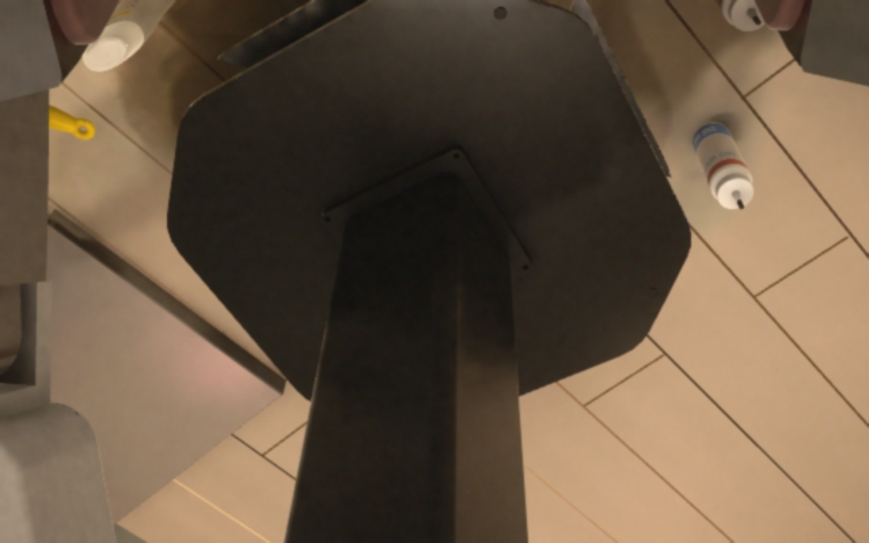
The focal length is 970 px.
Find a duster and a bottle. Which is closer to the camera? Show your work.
Duster: at (72, 125), depth ≈ 78.9 cm
Bottle: at (713, 145), depth ≈ 122.2 cm
Depths: 78.9 < 122.2
Answer: duster
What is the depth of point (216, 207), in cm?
106.4
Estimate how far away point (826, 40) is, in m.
0.112
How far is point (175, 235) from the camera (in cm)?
108.7
